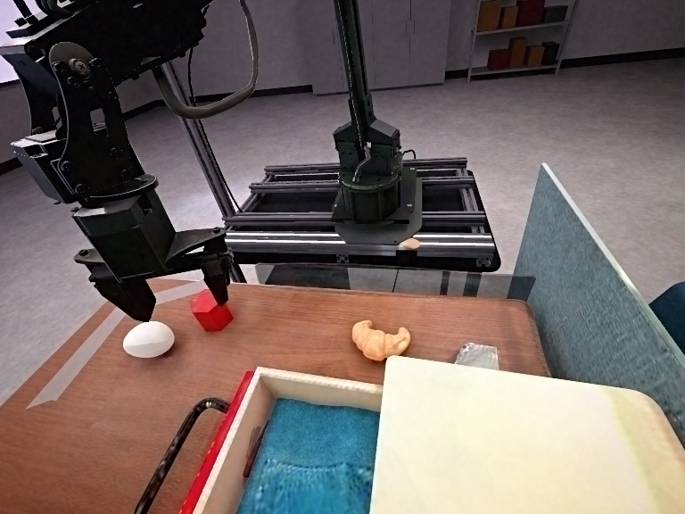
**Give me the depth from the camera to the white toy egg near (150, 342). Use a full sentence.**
From the viewpoint of this photo, the white toy egg near (150, 342) is 341 millimeters away.

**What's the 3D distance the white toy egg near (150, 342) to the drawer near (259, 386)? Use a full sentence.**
Measured in 3D, the distance from the white toy egg near (150, 342) to the drawer near (259, 386) is 190 millimeters.

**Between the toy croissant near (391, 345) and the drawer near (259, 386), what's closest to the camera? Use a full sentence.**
The toy croissant near (391, 345) and the drawer near (259, 386) differ in depth, and the closer of them is the drawer.

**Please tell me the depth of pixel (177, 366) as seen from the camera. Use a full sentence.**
The z-distance from the camera to pixel (177, 366) is 353 millimeters.

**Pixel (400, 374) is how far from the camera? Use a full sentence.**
Along the camera's viewing axis, pixel (400, 374) is 203 millimeters out.

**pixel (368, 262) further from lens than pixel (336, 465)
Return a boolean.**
True

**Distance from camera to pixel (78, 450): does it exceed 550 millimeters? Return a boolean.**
False

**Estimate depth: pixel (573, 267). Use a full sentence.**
Relative to the camera, pixel (573, 267) sits at a depth of 282 millimeters.

